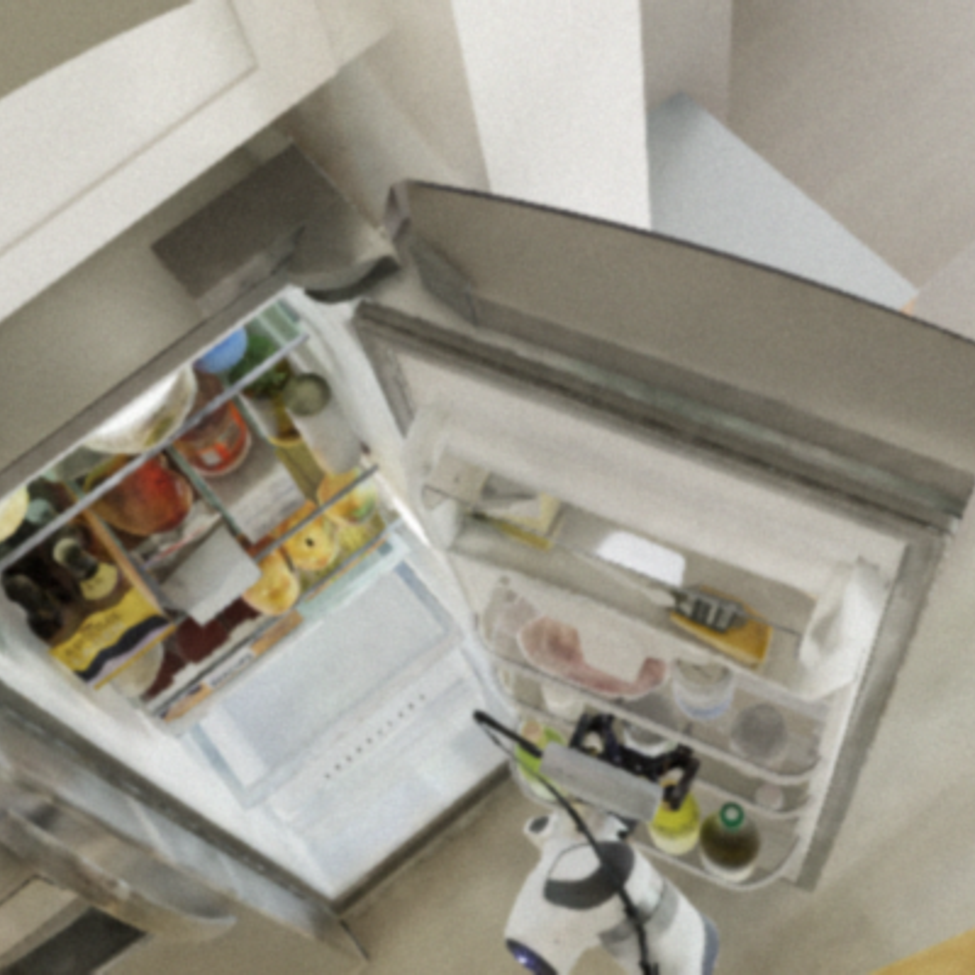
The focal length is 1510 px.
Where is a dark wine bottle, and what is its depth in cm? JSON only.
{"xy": [717, 847], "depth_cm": 187.0}
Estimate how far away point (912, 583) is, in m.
1.139
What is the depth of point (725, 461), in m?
1.103
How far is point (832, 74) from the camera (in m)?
3.294
